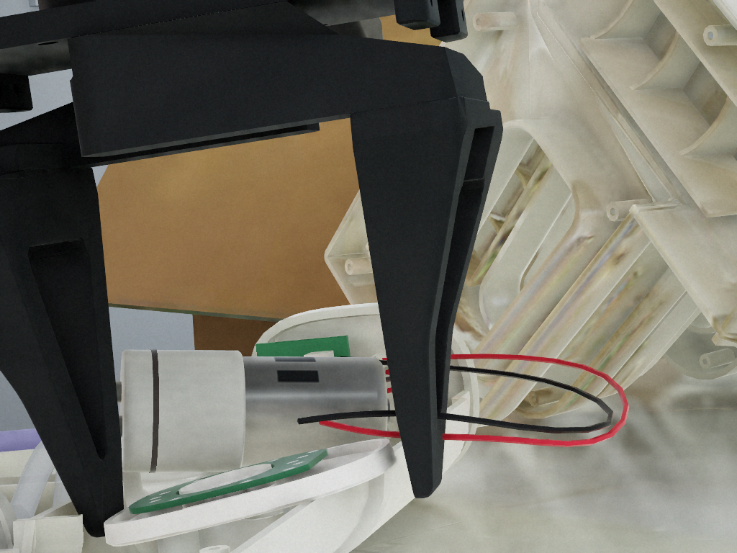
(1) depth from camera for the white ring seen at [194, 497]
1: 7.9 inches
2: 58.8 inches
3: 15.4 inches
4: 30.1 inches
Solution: 3
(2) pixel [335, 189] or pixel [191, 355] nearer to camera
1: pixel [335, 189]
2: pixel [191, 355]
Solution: 2
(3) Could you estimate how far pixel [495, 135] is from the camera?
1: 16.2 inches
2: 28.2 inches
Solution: 1
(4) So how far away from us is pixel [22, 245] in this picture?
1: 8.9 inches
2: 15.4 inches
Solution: 2
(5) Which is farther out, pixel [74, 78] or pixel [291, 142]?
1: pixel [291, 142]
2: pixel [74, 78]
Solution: 1
